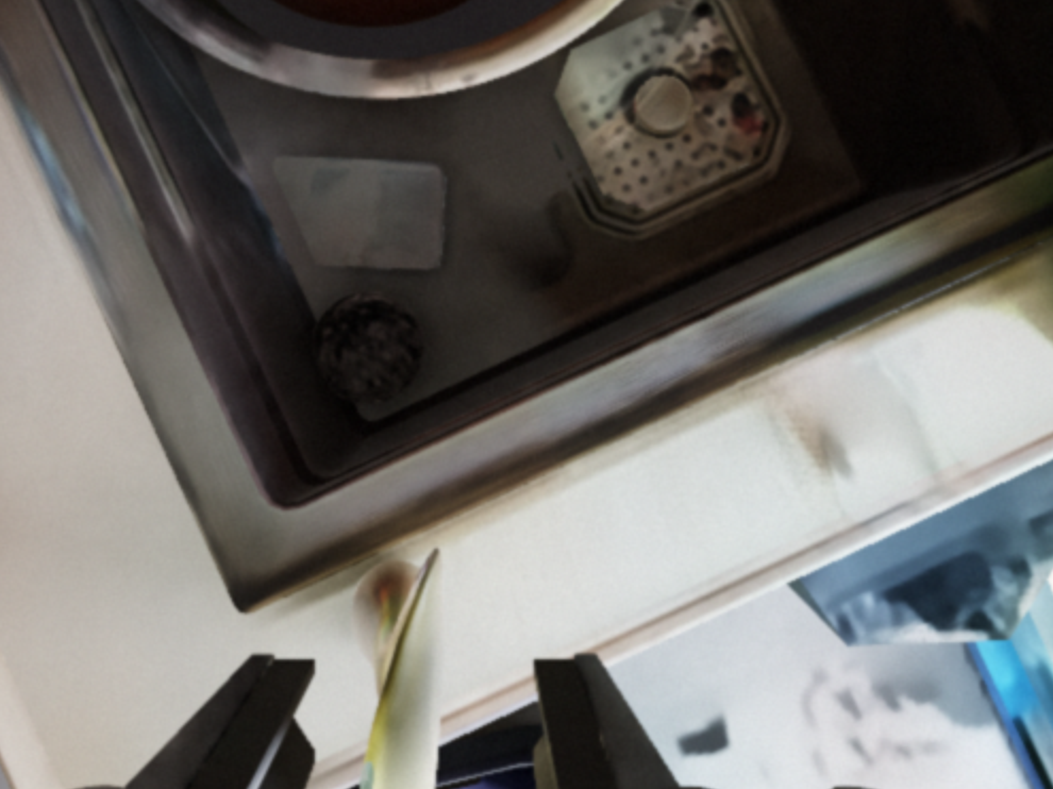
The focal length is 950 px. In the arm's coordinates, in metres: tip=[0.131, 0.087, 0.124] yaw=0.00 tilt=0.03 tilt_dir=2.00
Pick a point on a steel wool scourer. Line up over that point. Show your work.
Steel wool scourer: at (369, 358)
Where the gripper would land: (433, 660)
Error right in the picture ≈ -0.054 m
Error up in the picture ≈ 0.072 m
Picture right, in the arm's axes = (cos(yaw), sin(yaw)) = (cos(0.00), sin(0.00)) = (1.000, 0.000)
Picture up, in the arm's axes = (-sin(yaw), cos(yaw)) = (0.000, 1.000)
Move = error right × picture right + error up × picture up = -0.054 × (1.000, 0.000) + 0.072 × (0.000, 1.000) = (-0.054, 0.072) m
Goal = tip + move = (0.131, 0.087) + (-0.054, 0.072) = (0.077, 0.159) m
Length of the move = √((-0.054)² + 0.072²) = 0.090 m
Lined up to begin with (within 0.02 m)? 0.090 ≥ 0.02, so no
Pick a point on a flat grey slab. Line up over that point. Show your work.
Flat grey slab: at (405, 226)
Where the gripper would land: (433, 660)
Error right in the picture ≈ -0.037 m
Error up in the picture ≈ 0.151 m
Picture right, in the arm's axes = (cos(yaw), sin(yaw)) = (cos(0.00), sin(0.00)) = (1.000, 0.000)
Picture up, in the arm's axes = (-sin(yaw), cos(yaw)) = (0.000, 1.000)
Move = error right × picture right + error up × picture up = -0.037 × (1.000, 0.000) + 0.151 × (0.000, 1.000) = (-0.037, 0.151) m
Goal = tip + move = (0.131, 0.087) + (-0.037, 0.151) = (0.094, 0.238) m
Length of the move = √((-0.037)² + 0.151²) = 0.155 m
Lined up to begin with (within 0.02 m)? 0.155 ≥ 0.02, so no
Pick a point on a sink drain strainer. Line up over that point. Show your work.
Sink drain strainer: at (654, 115)
Where the gripper would land: (433, 660)
Error right in the picture ≈ 0.110 m
Error up in the picture ≈ 0.215 m
Picture right, in the arm's axes = (cos(yaw), sin(yaw)) = (cos(0.00), sin(0.00)) = (1.000, 0.000)
Picture up, in the arm's axes = (-sin(yaw), cos(yaw)) = (0.000, 1.000)
Move = error right × picture right + error up × picture up = 0.110 × (1.000, 0.000) + 0.215 × (0.000, 1.000) = (0.110, 0.215) m
Goal = tip + move = (0.131, 0.087) + (0.110, 0.215) = (0.241, 0.302) m
Length of the move = √(0.110² + 0.215²) = 0.242 m
Lined up to begin with (within 0.02 m)? 0.242 ≥ 0.02, so no
